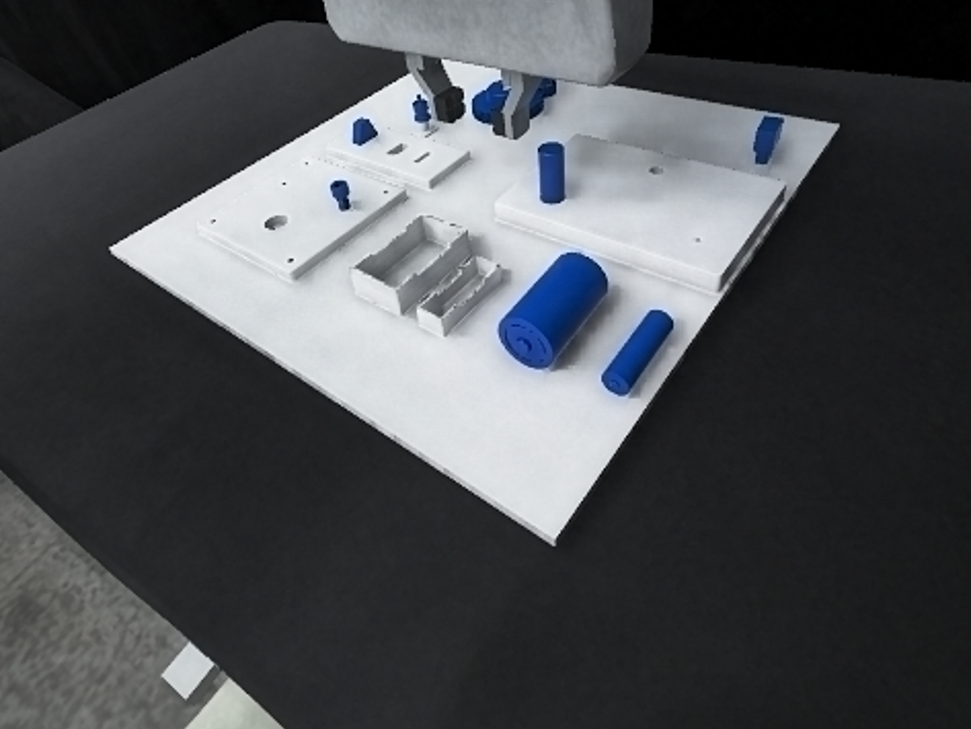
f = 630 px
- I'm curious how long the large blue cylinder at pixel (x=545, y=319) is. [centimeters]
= 6.6
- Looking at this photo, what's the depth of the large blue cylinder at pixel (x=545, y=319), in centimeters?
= 30.1
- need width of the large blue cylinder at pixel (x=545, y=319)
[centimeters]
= 3.1
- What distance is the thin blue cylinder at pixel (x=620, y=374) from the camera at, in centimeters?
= 29.0
